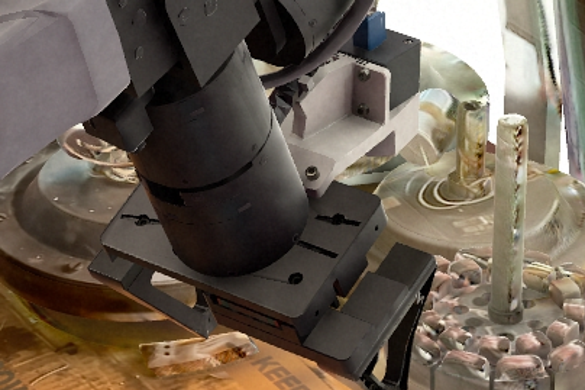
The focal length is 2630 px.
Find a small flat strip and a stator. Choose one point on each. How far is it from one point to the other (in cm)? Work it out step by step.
Small flat strip: at (219, 351), depth ≈ 159.0 cm
Stator: at (542, 316), depth ≈ 146.8 cm
Difference in the image plane ≈ 18.8 cm
Depth difference = 159.0 − 146.8 = 12.2 cm
Distance = √(difference in the image plane² + depth difference²) = √(18.8² + 12.2²) = 22.4 cm
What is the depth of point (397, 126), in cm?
109.0
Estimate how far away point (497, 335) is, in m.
1.451
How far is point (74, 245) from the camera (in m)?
1.593
